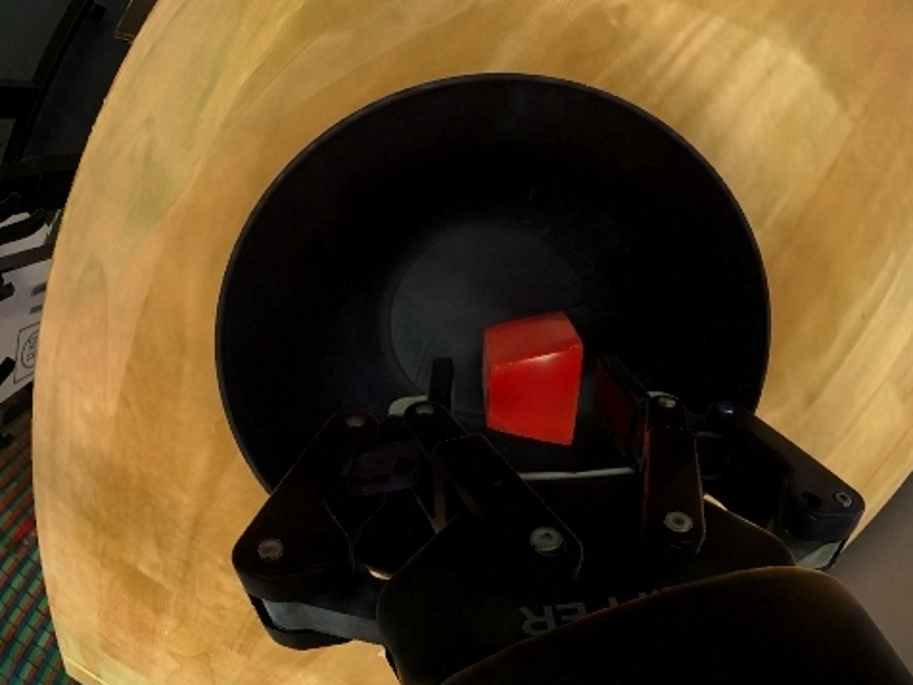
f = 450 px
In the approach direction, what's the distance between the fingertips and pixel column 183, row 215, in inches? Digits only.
0.9
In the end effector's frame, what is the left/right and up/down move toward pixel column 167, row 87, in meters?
0.149 to the left, 0.127 up
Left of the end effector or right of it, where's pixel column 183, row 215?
left
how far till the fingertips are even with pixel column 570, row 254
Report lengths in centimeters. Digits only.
1.7
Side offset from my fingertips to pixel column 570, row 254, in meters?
0.020 to the right
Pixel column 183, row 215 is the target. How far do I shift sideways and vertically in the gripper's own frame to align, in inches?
5.7 to the left, 2.7 up
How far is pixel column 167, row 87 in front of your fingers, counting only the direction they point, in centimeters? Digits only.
2.3
